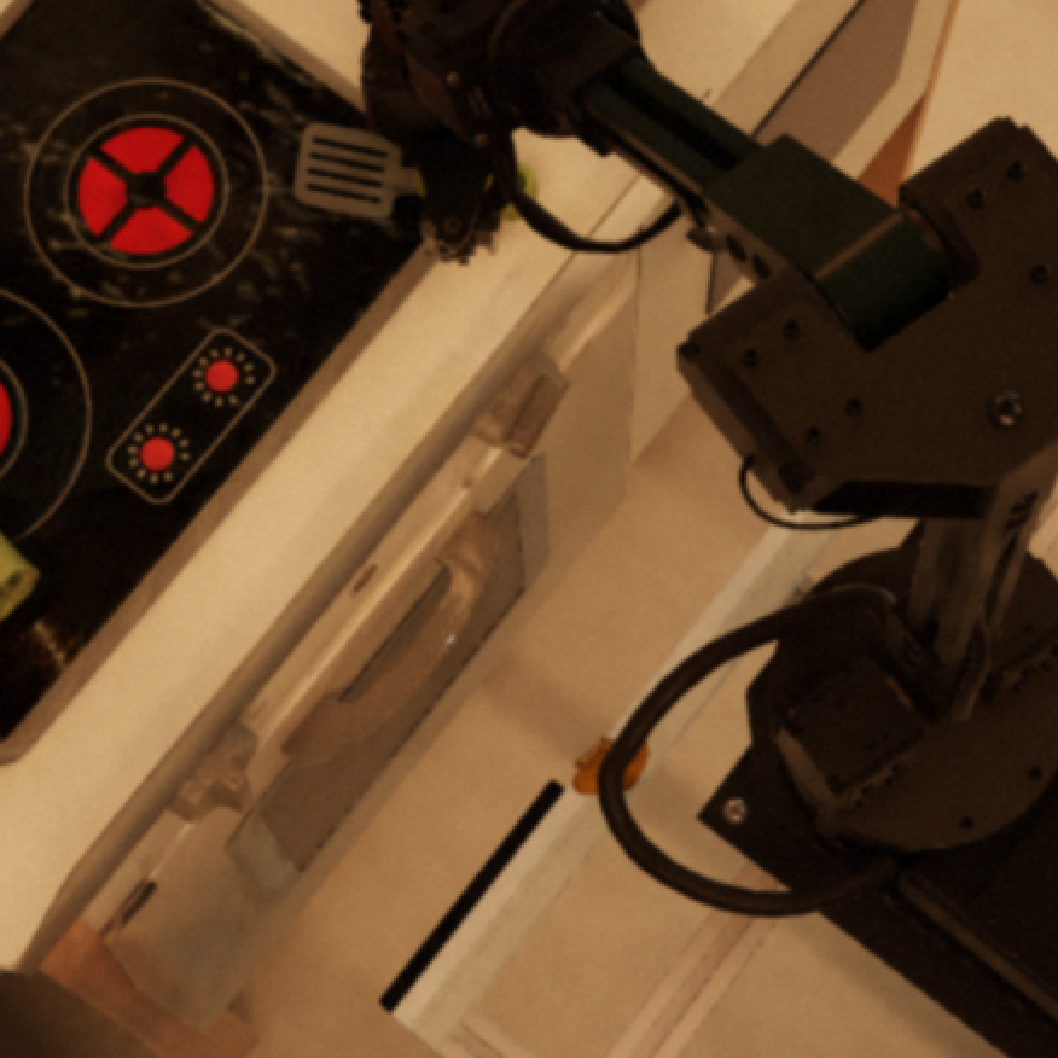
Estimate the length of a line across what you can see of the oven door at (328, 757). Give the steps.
Real size ≈ 34.3 cm
Endpoints: (144, 992), (630, 374)
Apparent size = √((630 - 144)² + (992 - 374)²) = 786 px
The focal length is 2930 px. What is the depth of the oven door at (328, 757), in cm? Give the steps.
Depth = focal length · real size / apparent size = 2930 · 34.3 / 786 = 127.9 cm
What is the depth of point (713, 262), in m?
1.351
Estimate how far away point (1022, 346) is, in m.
0.686
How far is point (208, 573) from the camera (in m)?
1.053
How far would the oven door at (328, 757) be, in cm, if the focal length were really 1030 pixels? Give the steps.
Depth = focal length · real size / apparent size = 1030 · 34.3 / 786 = 44.9 cm
